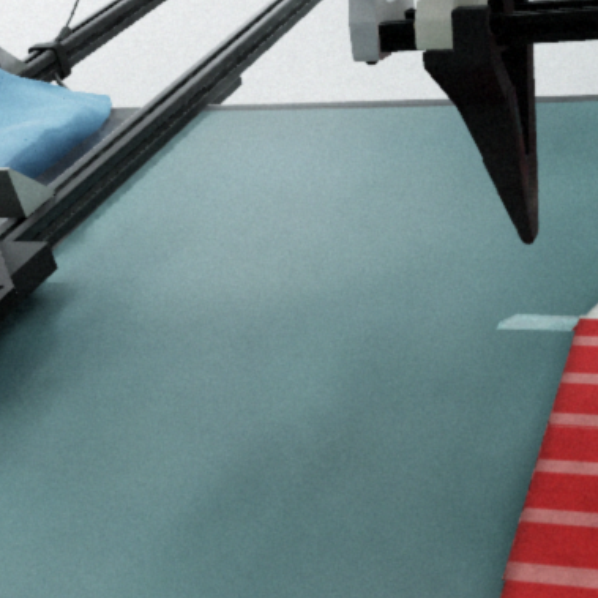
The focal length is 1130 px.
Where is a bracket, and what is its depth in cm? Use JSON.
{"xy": [21, 201], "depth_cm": 61.4}
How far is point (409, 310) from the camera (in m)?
0.517
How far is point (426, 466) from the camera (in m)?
0.423
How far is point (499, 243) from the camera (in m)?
0.554
